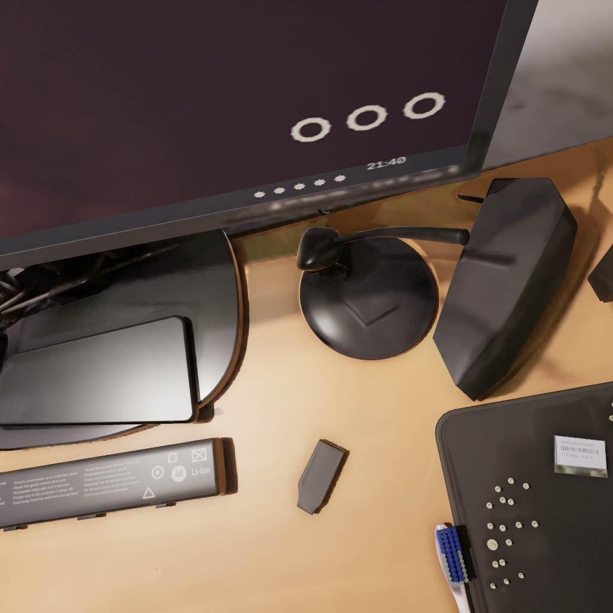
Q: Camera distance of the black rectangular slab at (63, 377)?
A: 12 inches.
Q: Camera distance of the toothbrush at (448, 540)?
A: 10 inches.
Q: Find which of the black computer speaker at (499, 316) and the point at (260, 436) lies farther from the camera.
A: The point at (260, 436).
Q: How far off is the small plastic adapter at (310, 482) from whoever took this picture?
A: 11 inches.
